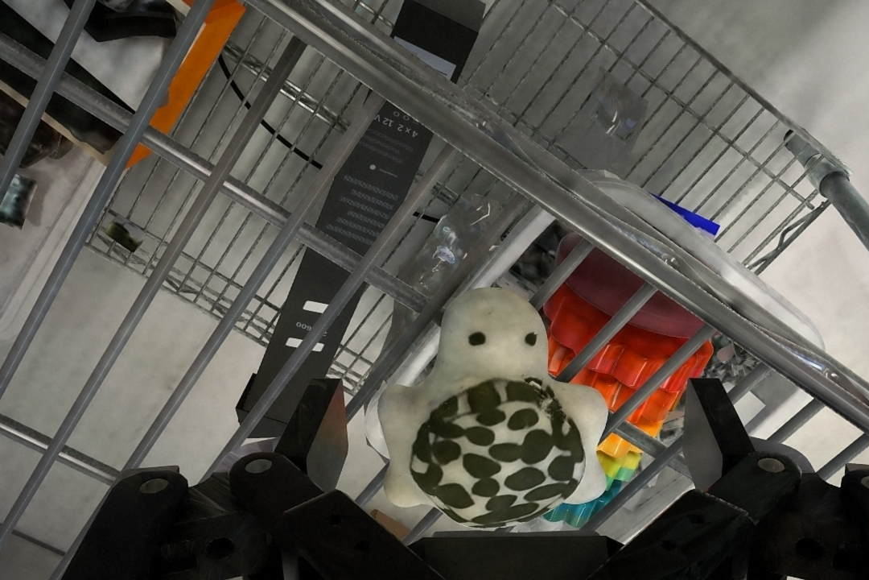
My hand camera: how far up or down to pixel (88, 43) from my aim? (in millimeters) Reply in plain English.
=> That's 64 mm up, gripper frame.
am I lined up on pixel (550, 173) to within 40 mm
Return a boolean.
=> false
What is the distance between the camera and pixel (550, 173)? (in millimeters) Reply in plain English.
=> Looks like 209 mm.
how far left-right is pixel (88, 43) relative to the hand
(in millimeters) Reply in plain English.
=> From here, 267 mm to the left.
